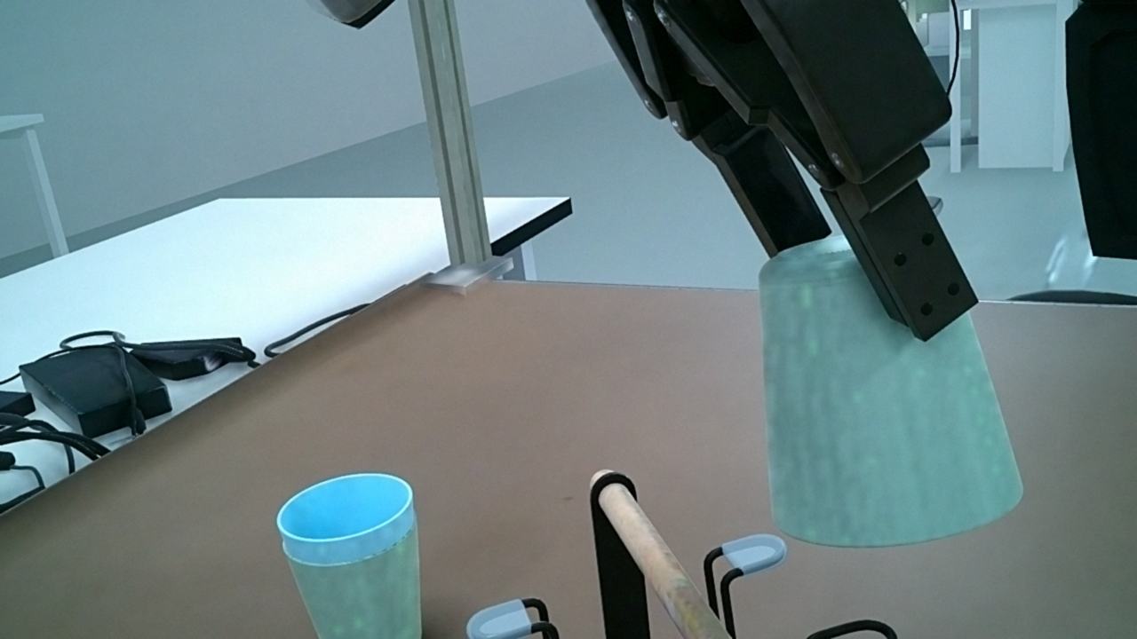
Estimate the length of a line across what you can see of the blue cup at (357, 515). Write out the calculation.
Physical size: about 7.4 cm
Edges: (281, 535), (412, 502)
Size in pixels = sqrt((412 - 281)^2 + (535 - 502)^2) = 135 px
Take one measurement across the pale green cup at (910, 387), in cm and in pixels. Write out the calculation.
Physical size: about 6.7 cm
Edges: (764, 398), (992, 381)
Size in pixels = sqrt((992 - 764)^2 + (398 - 381)^2) = 229 px
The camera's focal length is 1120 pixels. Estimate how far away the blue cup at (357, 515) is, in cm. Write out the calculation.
Distance = focal length * physical size / size in pixels = 1120 * 7.4 / 135 = 61.4 cm
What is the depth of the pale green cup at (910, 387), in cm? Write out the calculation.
Distance = focal length * physical size / size in pixels = 1120 * 6.7 / 229 = 32.8 cm
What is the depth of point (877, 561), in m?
0.699
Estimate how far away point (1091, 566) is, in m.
0.667
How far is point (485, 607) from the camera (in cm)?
70.3
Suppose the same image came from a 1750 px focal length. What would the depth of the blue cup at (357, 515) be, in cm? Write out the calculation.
Distance = focal length * physical size / size in pixels = 1750 * 7.4 / 135 = 95.9 cm
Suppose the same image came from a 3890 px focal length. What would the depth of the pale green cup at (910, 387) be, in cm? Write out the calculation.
Distance = focal length * physical size / size in pixels = 3890 * 6.7 / 229 = 113.8 cm
